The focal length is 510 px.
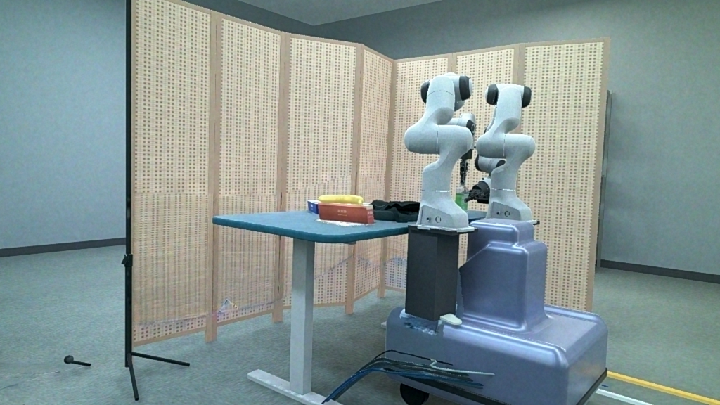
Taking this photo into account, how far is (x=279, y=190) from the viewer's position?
301.9 centimetres

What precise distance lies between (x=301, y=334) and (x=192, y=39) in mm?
1526

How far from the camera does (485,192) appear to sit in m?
2.635

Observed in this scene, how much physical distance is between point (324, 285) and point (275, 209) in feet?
1.924

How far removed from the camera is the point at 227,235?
275.3 centimetres

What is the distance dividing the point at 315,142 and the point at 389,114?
759 millimetres

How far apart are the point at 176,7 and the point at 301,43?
79.5 centimetres

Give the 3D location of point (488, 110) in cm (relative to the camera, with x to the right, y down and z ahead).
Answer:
(80.4, -58.0, 318.8)

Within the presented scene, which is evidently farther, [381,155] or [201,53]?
[381,155]

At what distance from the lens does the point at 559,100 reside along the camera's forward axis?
2.955 m

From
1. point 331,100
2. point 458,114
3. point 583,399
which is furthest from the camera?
point 458,114

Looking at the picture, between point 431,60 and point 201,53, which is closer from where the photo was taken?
point 201,53

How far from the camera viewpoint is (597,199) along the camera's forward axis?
2.891 m

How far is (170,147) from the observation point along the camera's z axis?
2442mm

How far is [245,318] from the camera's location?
289.2 centimetres

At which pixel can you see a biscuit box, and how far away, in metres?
(365, 211), 1.983 metres

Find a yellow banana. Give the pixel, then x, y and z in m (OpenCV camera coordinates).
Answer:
(338, 197), at (-0.086, -0.018, 2.045)

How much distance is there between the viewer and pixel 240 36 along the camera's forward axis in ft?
8.947

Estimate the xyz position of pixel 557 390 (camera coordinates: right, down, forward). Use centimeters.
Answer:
(63.1, 60.2, 162.8)
